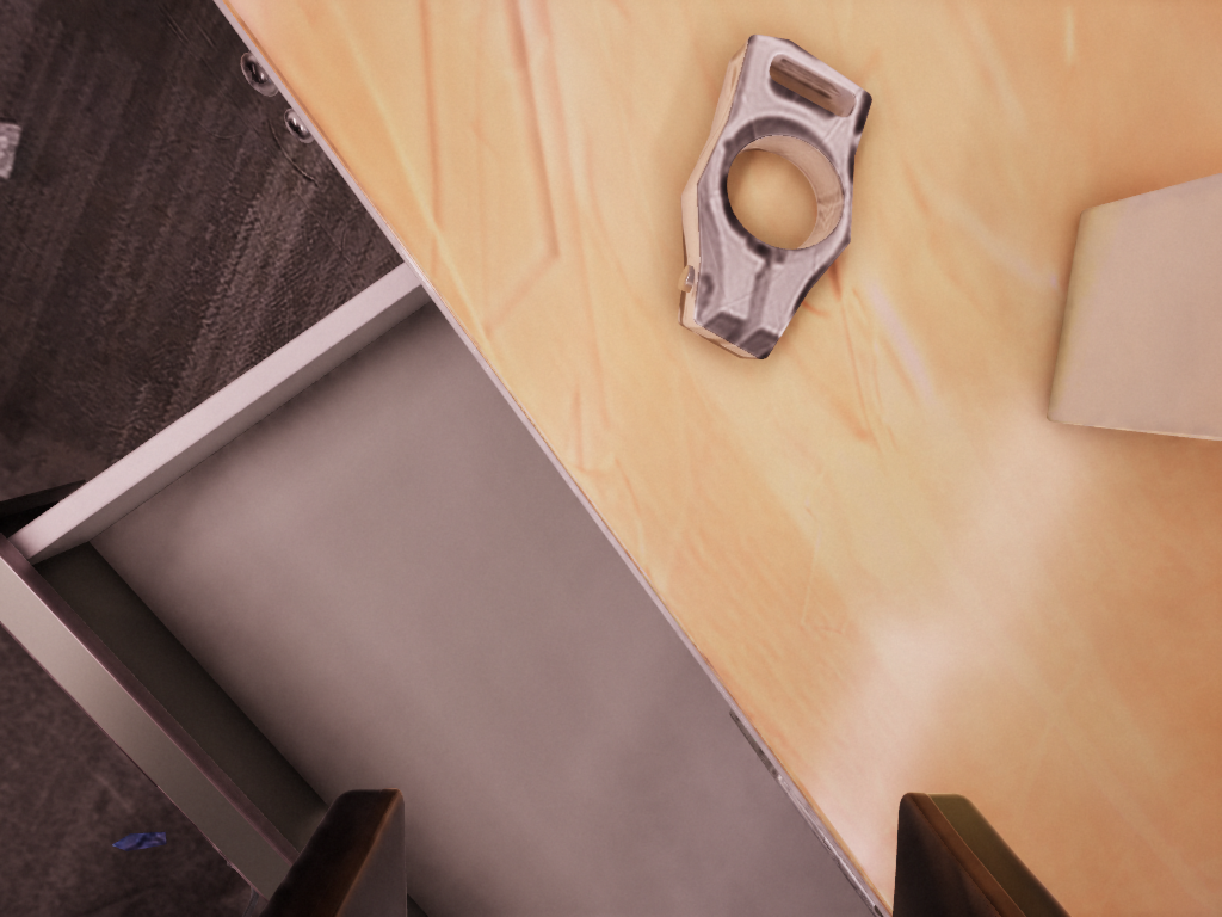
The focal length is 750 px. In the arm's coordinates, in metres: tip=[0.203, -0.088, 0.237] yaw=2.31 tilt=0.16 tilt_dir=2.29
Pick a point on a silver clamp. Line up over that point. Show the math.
Silver clamp: at (803, 106)
Going straight down, the gripper lands at: (528, 489)
Gap right in the image ≈ 0.040 m
Gap up in the image ≈ 0.103 m
Image right, in the arm's axes = (cos(yaw), sin(yaw)) = (cos(2.31), sin(2.31)) = (-0.674, 0.739)
Image up, in the arm's axes = (-sin(yaw), cos(yaw)) = (-0.739, -0.674)
Move = gap right · image right + gap up · image up = 0.040 · (-0.674, 0.739) + 0.103 · (-0.739, -0.674) = (-0.103, -0.040) m
Goal = tip + move = (0.203, -0.088) + (-0.103, -0.040) = (0.100, -0.128) m
Length of the move = √((-0.103)² + (-0.040)²) = 0.110 m
Already lined up (within 0.02 m)? 0.110 ≥ 0.02, so no
